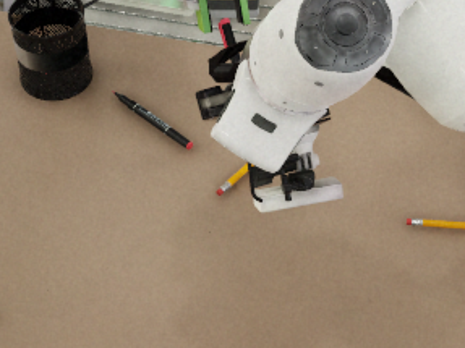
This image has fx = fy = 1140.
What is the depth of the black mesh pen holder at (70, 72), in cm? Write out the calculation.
Actual size ~ 7.9 cm
Edge pixels: (14, 49), (87, 39)
Size in pixels = sqrt((87 - 14)**2 + (49 - 39)**2) = 74 px
Depth = focal length * actual size / size in pixels = 1140 * 7.9 / 74 = 121.7 cm
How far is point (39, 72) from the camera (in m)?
1.265
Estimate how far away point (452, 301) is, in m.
1.133
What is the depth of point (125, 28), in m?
1.581
